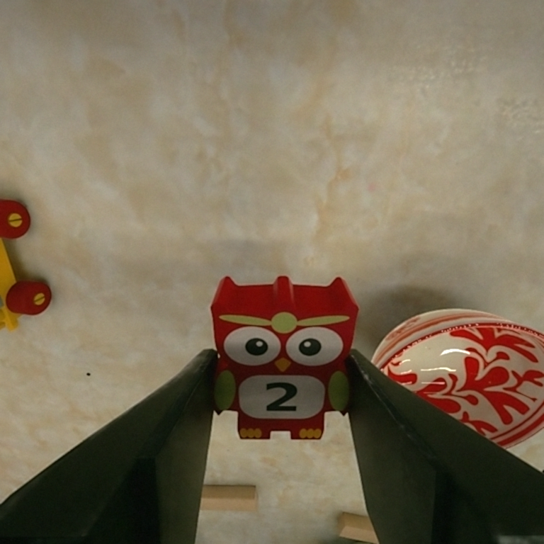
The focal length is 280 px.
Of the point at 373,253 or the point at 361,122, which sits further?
the point at 373,253

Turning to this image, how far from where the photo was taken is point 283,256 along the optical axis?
0.670 feet

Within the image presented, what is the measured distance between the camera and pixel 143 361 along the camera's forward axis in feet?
0.852

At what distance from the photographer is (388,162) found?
0.566 ft

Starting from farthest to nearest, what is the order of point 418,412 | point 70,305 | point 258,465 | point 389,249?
1. point 258,465
2. point 70,305
3. point 389,249
4. point 418,412

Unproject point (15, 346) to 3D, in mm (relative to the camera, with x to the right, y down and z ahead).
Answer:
(-246, 71, 264)

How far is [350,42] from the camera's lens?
14.9 centimetres

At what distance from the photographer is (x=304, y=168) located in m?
0.178

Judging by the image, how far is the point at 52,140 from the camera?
0.598ft

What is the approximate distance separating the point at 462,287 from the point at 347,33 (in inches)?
7.09

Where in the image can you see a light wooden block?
[214,502]

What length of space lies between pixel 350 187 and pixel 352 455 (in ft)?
0.913

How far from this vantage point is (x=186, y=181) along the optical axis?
187 millimetres

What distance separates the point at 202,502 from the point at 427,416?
1.208 feet

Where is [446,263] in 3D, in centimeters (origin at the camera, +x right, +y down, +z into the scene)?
(12.5, -0.6, 19.7)

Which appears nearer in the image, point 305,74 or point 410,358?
point 305,74

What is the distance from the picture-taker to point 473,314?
16.0 cm

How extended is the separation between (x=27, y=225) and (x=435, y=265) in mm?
299
